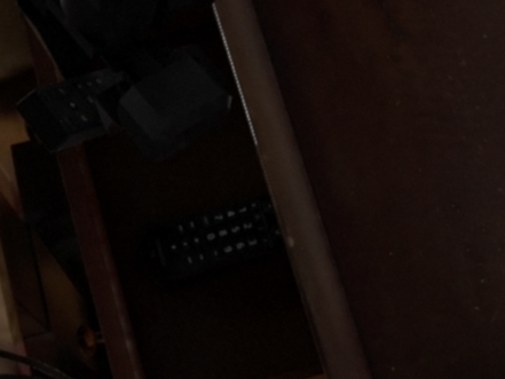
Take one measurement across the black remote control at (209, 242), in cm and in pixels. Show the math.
Actual size ≈ 5.0 cm
Edges: (201, 212), (217, 267)
Apparent size = √((217 − 201)² + (267 − 212)²) = 57 px
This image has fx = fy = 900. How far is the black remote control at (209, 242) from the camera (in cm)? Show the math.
Depth = focal length × actual size ÷ apparent size = 900 × 5.0 ÷ 57 = 78.9 cm
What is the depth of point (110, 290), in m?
0.676
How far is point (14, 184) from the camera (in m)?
1.372
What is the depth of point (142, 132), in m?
0.529
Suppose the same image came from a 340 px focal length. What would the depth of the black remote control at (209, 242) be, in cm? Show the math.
Depth = focal length × actual size ÷ apparent size = 340 × 5.0 ÷ 57 = 29.8 cm
